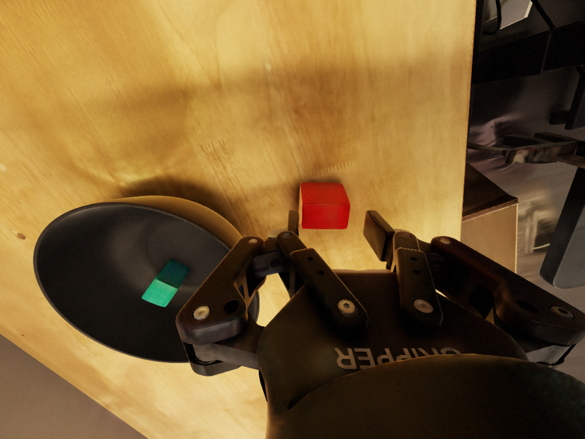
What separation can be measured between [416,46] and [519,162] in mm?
249

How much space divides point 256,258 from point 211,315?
0.144 feet

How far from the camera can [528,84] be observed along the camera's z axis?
78.8 cm

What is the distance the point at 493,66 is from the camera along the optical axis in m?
0.558

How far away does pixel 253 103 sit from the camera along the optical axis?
0.549 ft

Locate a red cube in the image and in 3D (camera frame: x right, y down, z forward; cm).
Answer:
(328, 204), at (2.9, -1.2, 17.1)

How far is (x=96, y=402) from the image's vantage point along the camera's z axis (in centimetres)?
38.7

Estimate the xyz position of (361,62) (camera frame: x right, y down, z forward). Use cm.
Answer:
(5.1, -11.7, 15.6)

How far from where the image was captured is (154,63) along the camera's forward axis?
6.13 inches

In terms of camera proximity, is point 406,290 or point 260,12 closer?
point 406,290

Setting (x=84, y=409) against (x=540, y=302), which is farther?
(x=84, y=409)

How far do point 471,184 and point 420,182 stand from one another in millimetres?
636

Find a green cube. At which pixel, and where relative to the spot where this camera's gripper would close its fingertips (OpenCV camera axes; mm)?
[156, 295], offset (-165, 75, 40)

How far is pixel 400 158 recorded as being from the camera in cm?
18.7

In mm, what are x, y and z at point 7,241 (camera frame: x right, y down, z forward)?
(-304, 23, 223)

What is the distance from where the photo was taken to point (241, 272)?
0.093 metres

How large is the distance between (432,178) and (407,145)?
0.139 feet

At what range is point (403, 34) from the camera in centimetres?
14.9

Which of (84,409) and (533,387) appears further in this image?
(84,409)
